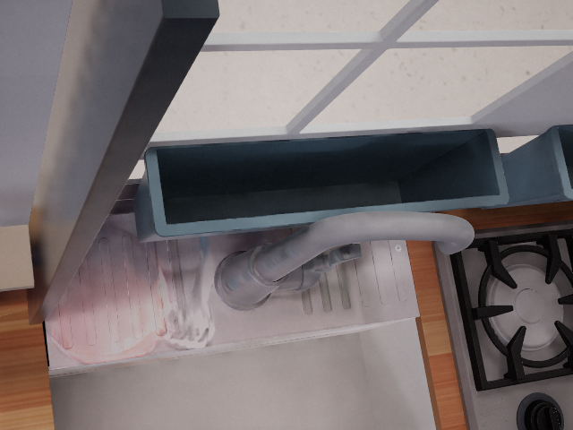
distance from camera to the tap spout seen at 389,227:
50.9cm
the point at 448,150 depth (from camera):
63.9cm
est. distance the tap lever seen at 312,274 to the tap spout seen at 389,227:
16.3cm
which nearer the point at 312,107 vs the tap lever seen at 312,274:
the point at 312,107
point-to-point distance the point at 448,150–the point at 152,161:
24.1cm
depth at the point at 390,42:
40.9cm
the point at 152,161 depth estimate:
51.2cm
